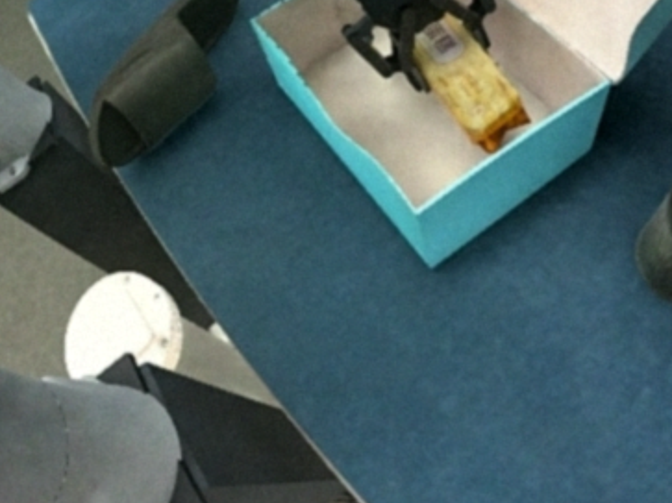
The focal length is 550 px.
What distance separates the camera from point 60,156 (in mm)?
707

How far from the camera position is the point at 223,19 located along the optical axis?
0.664m

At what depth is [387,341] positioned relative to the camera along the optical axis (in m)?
0.470

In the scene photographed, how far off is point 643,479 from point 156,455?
41.4 centimetres

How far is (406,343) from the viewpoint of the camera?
0.465 meters

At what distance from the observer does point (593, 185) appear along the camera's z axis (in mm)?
478

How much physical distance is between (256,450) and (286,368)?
217mm

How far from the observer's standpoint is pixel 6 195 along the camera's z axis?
27.34 inches

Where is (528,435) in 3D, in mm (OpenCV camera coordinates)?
(154, 149, 410)

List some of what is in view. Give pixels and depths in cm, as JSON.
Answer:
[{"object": "shoe", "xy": [171, 95], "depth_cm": 56.1}]

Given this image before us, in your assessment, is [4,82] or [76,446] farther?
[4,82]

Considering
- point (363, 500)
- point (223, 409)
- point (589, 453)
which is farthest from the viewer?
point (223, 409)

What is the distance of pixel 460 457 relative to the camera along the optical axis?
0.418m

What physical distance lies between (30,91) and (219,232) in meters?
0.390

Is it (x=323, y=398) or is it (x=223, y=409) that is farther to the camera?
(x=223, y=409)

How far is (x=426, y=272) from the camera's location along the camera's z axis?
0.484 meters

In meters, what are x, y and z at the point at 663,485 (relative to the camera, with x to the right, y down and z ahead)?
(0.263, 0.190, 0.364)

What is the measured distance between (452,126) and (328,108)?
0.439 feet
